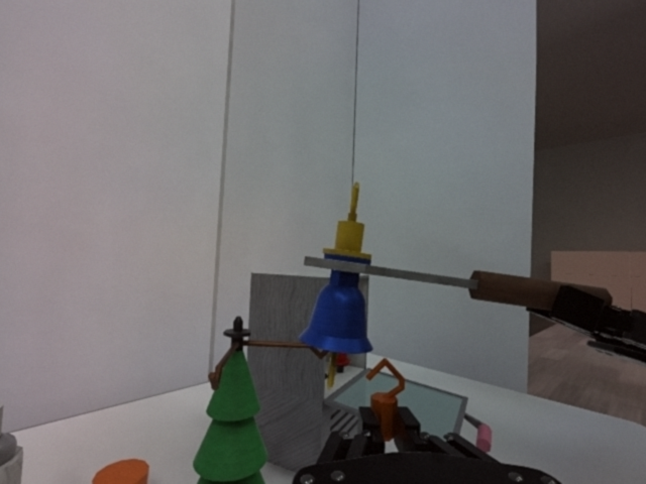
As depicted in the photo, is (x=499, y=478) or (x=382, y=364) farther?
(x=382, y=364)

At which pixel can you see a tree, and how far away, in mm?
(216, 463), 230 mm

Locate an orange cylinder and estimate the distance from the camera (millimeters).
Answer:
(386, 400), 169 millimeters

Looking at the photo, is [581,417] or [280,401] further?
[581,417]

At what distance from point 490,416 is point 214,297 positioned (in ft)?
1.664

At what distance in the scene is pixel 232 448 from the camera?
234 millimetres

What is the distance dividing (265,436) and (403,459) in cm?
31.4

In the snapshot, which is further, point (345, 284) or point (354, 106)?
point (354, 106)

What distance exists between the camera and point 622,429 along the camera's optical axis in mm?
501

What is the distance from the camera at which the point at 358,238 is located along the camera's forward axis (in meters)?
0.185

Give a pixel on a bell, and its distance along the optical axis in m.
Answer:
(335, 315), 0.174 m

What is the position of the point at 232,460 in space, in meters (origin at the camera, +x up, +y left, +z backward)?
(-0.150, 0.062, -0.231)

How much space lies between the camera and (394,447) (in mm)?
428

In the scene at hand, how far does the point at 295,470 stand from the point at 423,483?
31.3 cm

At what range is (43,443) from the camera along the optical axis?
1.335ft

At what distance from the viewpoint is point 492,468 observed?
118 millimetres

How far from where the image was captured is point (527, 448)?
43.7 cm

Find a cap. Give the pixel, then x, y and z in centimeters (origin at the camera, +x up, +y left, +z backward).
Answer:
(346,246), at (-0.3, -1.3, -18.4)

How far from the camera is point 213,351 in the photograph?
25.05 inches

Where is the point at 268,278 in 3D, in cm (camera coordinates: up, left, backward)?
(-4.4, 6.4, -39.8)

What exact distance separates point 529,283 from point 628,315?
4.4 centimetres
